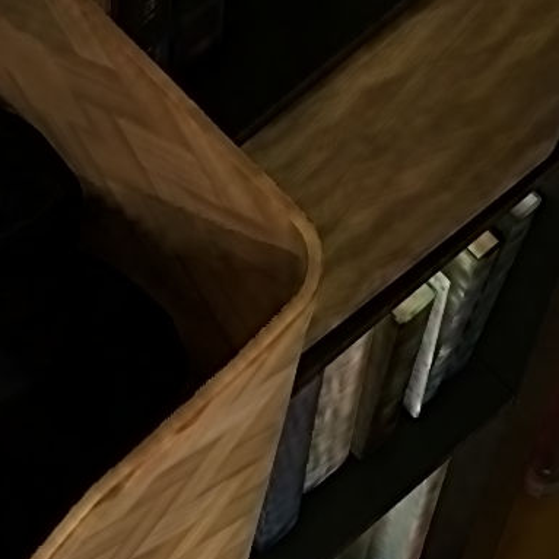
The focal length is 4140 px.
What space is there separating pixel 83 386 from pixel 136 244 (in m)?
0.07

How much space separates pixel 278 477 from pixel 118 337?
2.867 feet

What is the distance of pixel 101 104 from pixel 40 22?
27 millimetres

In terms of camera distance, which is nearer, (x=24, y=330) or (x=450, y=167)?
(x=24, y=330)

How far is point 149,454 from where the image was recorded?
40.04 inches

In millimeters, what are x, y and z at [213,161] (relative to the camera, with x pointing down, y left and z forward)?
(-30, 17, 1055)

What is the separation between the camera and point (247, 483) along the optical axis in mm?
1152

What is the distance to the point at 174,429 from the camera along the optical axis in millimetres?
1020

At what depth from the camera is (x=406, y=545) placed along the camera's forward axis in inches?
92.37

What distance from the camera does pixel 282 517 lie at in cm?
204.6

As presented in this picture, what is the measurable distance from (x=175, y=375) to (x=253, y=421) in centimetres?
3.0

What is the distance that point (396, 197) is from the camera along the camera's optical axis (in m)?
1.65

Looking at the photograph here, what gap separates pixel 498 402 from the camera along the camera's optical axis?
2.12 meters

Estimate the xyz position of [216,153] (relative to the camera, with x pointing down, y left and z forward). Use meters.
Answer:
(-0.032, 0.016, 1.049)

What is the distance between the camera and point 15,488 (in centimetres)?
115.5

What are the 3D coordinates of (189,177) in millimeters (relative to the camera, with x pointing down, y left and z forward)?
(-27, 24, 1079)

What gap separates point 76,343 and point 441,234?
665 mm

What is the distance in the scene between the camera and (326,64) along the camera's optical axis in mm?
1414

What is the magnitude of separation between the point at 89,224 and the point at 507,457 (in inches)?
42.68
